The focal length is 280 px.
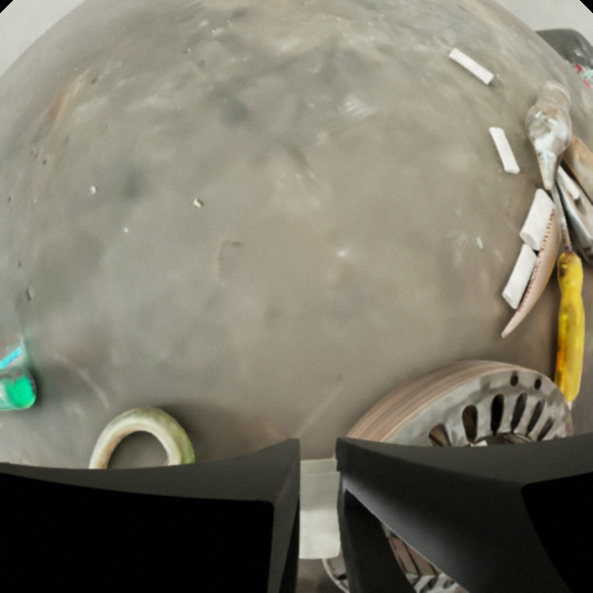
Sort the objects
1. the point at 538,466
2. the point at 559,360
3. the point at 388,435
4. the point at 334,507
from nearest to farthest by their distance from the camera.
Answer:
the point at 538,466
the point at 334,507
the point at 388,435
the point at 559,360

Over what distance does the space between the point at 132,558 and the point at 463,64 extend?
241mm

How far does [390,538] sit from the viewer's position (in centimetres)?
9.9

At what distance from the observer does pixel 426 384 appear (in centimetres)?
9.3

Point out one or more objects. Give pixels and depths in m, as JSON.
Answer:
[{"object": "small white block", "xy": [519, 283], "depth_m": 0.107}, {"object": "yellow screwdriver", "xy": [567, 274], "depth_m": 0.098}, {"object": "green handled scissors", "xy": [178, 455], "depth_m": 0.093}]

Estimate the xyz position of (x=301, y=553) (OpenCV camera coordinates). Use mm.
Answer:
(1, 68, 53)

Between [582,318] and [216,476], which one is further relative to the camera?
[582,318]

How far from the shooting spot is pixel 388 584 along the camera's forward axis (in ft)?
0.091

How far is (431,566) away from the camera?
80 millimetres

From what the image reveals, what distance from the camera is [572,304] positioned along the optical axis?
96 millimetres

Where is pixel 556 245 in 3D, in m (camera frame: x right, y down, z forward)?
(0.140, -0.028, 0.105)

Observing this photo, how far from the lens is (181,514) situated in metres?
0.022

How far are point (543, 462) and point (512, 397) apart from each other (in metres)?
0.098

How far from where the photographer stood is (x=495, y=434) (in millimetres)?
78

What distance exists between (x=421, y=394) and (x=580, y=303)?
108 mm

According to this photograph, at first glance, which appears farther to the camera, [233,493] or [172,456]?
[172,456]

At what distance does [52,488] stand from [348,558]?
2.06 inches

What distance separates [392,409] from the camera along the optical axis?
0.091 metres
